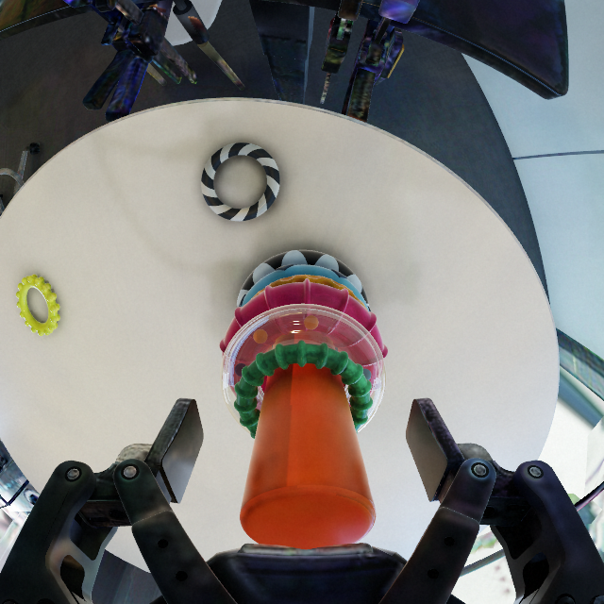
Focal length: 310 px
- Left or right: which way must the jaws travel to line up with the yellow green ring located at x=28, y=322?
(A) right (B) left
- B
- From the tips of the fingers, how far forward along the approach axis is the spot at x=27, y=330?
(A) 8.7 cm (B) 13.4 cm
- B
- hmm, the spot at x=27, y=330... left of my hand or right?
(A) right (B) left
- B
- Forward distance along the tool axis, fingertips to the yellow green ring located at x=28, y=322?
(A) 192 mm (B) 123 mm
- B
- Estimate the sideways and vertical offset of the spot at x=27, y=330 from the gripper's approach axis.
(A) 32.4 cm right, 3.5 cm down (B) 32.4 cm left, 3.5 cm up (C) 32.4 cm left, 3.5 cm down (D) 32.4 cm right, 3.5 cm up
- C
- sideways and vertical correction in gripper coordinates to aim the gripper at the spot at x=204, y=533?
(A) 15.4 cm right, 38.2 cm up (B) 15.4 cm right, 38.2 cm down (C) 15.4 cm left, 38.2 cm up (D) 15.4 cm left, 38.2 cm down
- D
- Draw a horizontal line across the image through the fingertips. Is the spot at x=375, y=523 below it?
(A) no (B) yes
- B
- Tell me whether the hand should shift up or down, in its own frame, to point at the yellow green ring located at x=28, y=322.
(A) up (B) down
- B
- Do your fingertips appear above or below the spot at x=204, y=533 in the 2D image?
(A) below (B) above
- B
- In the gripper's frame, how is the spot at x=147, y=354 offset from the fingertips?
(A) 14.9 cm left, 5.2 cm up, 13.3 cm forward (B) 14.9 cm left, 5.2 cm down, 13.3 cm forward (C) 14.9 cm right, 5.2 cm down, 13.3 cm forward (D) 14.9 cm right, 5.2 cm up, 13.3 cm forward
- B
